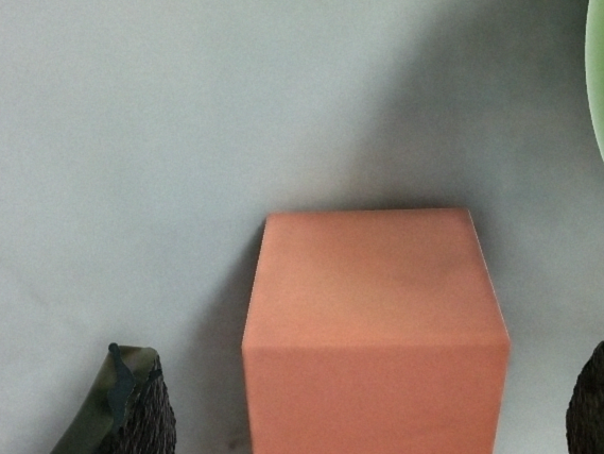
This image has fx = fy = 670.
The light red cube @ (359, 404) appears at a camera distance of 4 inches.
Measured from the camera, the point at (259, 134) is 4 inches away.
Comparing the point at (222, 168) with the point at (138, 452), the nearer to the camera is the point at (138, 452).
The point at (56, 365) is at a depth of 5 inches.
Straight-line distance, the point at (323, 410) to the point at (138, 452): 1 inch.
